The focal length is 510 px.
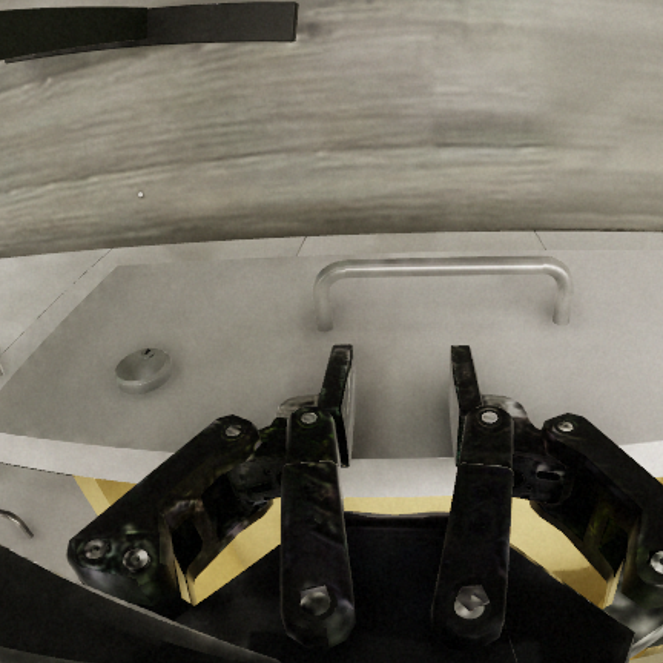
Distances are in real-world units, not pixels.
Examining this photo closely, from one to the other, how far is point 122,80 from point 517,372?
98.5 centimetres

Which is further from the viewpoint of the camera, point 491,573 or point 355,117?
point 355,117

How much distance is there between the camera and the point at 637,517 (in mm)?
85

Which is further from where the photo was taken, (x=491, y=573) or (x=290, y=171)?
(x=290, y=171)

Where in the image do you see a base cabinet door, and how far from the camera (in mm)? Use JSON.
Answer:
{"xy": [19, 293], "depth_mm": 819}

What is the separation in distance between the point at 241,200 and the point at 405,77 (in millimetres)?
393

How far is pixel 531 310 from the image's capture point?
0.213 metres

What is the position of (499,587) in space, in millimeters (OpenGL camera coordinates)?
(26, -43, -74)

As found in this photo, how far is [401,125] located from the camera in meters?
0.855

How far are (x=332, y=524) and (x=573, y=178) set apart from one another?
37.26 inches

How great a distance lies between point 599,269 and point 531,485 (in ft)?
0.547

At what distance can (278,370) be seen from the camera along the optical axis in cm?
19.7

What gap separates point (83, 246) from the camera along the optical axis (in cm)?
108.3

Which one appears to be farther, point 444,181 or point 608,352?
point 444,181

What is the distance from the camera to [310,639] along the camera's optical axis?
71mm

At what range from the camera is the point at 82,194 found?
1.012m

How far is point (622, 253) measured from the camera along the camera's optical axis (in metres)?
0.252

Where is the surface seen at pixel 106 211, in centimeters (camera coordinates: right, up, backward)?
(-49.9, 25.3, -102.7)
